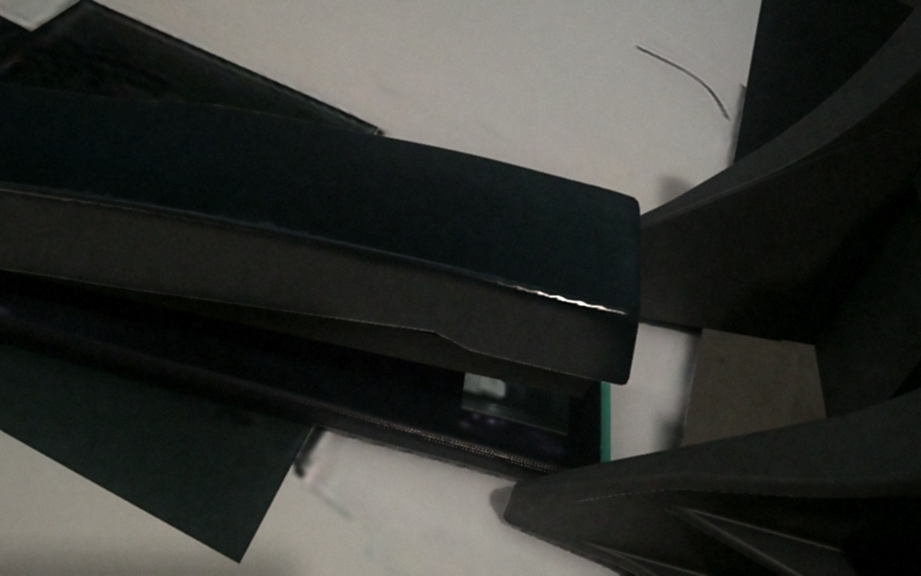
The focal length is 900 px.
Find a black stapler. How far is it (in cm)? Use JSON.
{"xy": [107, 271], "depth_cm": 17.1}
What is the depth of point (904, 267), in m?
0.207
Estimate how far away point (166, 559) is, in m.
0.172
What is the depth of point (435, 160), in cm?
17.8
